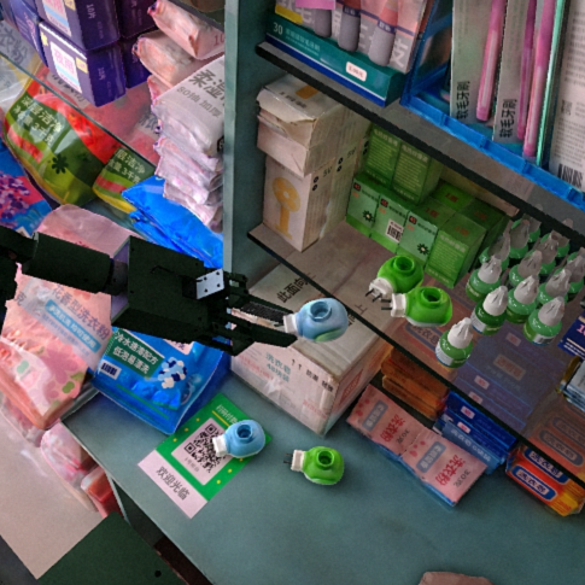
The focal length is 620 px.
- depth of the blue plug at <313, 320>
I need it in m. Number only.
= 0.757
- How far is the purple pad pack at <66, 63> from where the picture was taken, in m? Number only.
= 1.009
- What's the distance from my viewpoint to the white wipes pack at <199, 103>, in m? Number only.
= 0.760
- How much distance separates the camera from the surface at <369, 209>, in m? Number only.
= 0.863
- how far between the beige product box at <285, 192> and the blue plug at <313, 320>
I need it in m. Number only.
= 0.179
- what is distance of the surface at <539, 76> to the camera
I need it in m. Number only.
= 0.519
